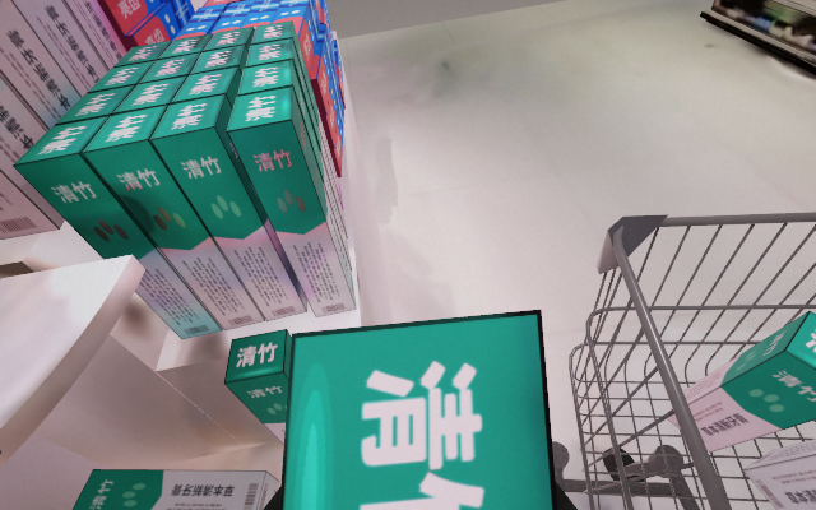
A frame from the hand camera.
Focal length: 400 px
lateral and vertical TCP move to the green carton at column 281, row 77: 104 mm left, 76 mm up
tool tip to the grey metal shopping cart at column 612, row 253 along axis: 239 mm
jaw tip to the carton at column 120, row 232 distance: 332 mm
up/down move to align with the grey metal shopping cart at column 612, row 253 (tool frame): 57 mm down
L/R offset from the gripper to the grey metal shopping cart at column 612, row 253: 167 mm right
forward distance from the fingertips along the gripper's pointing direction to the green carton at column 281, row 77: 290 mm
